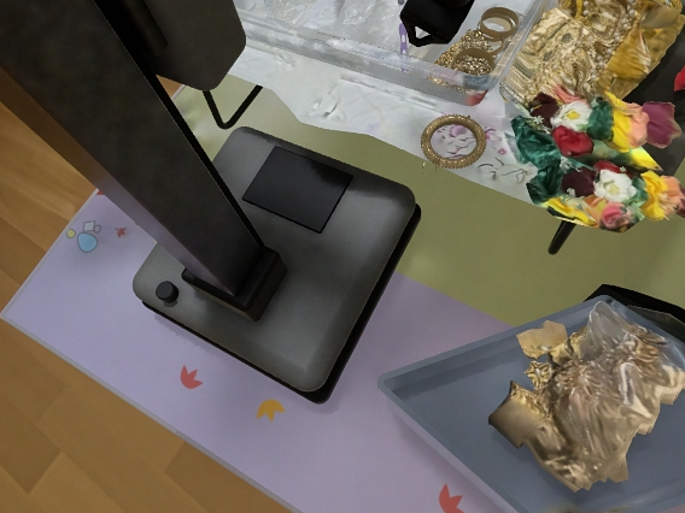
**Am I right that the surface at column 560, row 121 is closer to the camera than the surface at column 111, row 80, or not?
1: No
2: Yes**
1

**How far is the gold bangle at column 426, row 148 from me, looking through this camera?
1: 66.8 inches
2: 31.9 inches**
2

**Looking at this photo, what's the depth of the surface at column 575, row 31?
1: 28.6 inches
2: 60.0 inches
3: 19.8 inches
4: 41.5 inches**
1

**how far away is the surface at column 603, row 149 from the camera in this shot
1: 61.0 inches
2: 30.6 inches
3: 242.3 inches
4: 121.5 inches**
2

